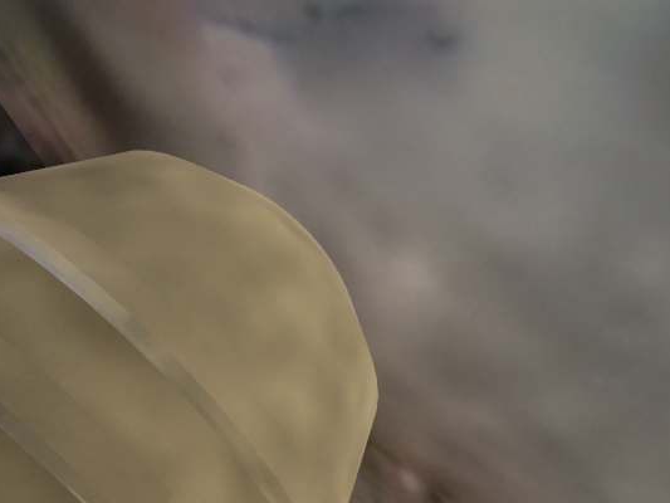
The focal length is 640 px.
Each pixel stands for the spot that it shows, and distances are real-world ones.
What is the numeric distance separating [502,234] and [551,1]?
38 millimetres

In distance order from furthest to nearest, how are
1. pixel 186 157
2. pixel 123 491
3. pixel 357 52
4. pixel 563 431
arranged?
pixel 186 157 > pixel 563 431 > pixel 357 52 > pixel 123 491

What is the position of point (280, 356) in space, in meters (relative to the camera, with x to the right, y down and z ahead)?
(-0.008, 0.016, 0.098)

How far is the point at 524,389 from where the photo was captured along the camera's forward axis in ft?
0.397

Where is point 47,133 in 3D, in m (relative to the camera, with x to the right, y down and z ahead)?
(-0.078, -0.032, 0.174)

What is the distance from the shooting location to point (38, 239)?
0.279 feet

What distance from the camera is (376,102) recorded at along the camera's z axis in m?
0.102

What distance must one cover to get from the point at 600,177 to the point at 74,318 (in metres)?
0.074

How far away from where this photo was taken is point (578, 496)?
0.429 feet

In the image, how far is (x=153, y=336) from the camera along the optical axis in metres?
0.082

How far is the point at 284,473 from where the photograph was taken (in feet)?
0.292

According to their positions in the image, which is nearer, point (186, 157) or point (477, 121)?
point (477, 121)

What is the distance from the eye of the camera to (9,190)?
10.1 cm

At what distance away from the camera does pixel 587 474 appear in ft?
0.410

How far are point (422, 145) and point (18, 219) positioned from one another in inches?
2.36

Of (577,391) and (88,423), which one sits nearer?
(88,423)

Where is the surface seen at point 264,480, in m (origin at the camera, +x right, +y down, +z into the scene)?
(-0.009, 0.031, 0.085)

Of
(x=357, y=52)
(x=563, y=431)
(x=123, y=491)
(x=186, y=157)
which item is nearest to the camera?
(x=123, y=491)

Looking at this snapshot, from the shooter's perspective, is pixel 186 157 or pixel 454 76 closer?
pixel 454 76

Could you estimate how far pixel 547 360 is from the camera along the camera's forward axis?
0.369ft

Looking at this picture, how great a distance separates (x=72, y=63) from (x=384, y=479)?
137 millimetres

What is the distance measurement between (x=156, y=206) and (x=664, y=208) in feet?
0.247
